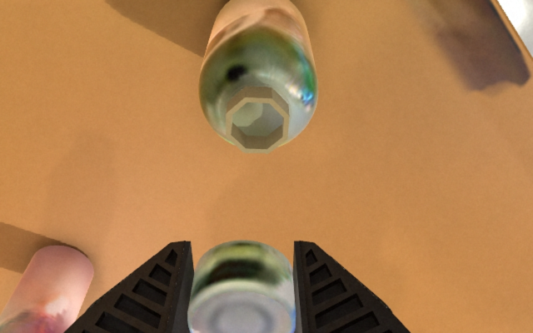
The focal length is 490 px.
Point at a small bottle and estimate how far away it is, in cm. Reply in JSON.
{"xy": [260, 94], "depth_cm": 13.1}
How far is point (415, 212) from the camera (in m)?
0.24
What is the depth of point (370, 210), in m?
0.24
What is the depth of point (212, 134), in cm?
21.9
